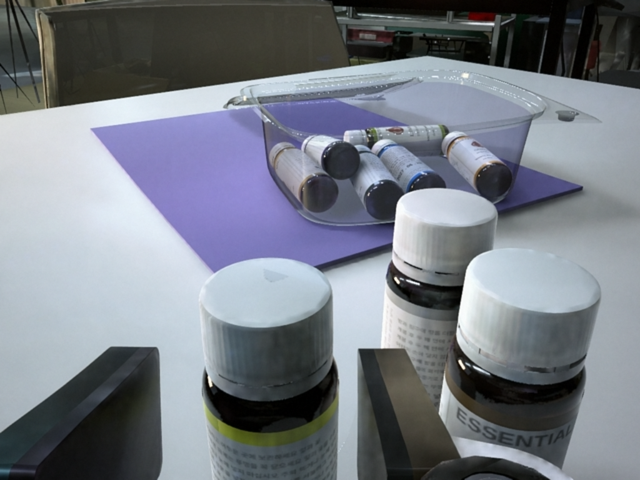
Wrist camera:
**Question:** Could you estimate how far the clear plastic box @ column 338, row 195 is from the camera?
**Answer:** Close to 11.6 in.

**Question:** Of the two, the spot at column 370, row 272 and the spot at column 531, row 272, which is closest to the camera?
**Answer:** That's the spot at column 531, row 272.

**Question:** Could you estimate how far the spot at column 177, row 259 is from the camera?
**Answer:** I'd say 11.2 in.

**Question:** How much is the distance from the clear plastic box @ column 338, row 195 to the spot at column 370, row 272?
**Answer:** Looks like 1.9 in.

**Question:** What distance separates the spot at column 154, row 183 from the camera?
**Answer:** The depth is 14.7 in.

**Question:** How much is the distance from the spot at column 177, row 259 to the spot at column 431, row 8?
**Answer:** Straight line: 60.2 in.

**Question:** I'm wondering how far the spot at column 531, row 272 is from the spot at column 27, row 270.
**Answer:** It's about 10.2 in.

**Question:** What distance is there between the spot at column 225, row 397 and the spot at column 154, row 183?
**Answer:** Looks like 12.3 in.

